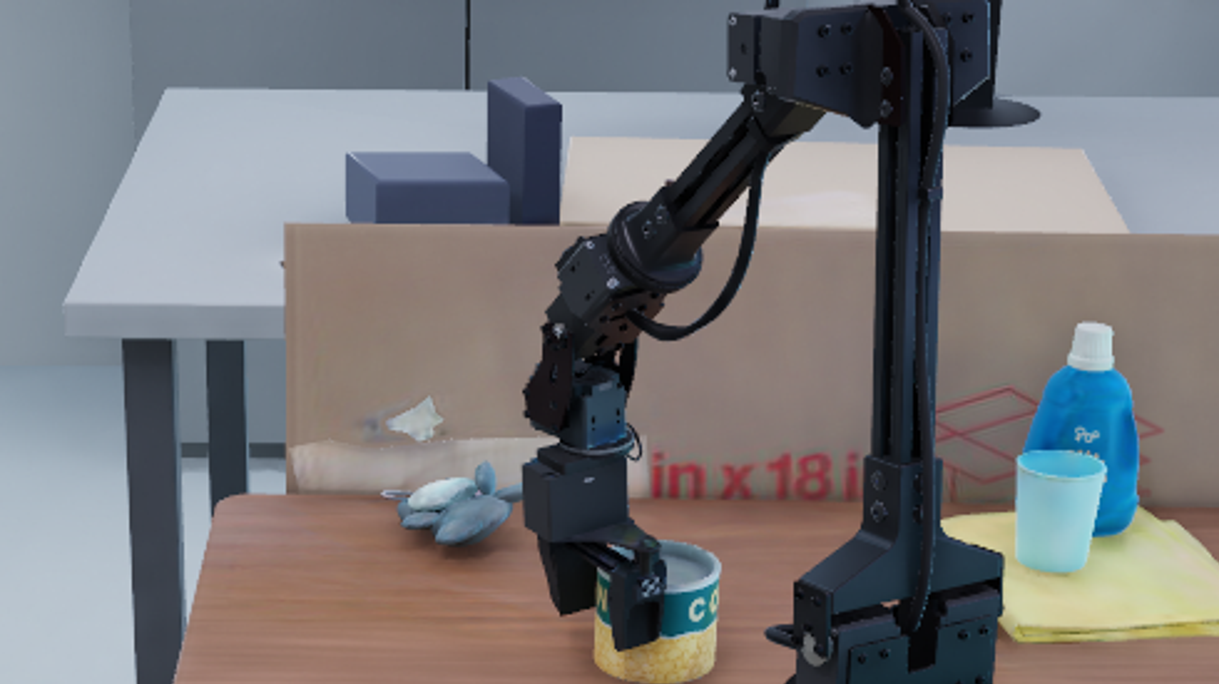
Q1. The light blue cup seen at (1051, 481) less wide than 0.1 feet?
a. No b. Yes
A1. a.

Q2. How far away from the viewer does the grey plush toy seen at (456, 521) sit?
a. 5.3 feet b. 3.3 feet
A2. a.

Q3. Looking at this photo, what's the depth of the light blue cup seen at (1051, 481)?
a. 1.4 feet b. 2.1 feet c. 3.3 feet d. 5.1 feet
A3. d.

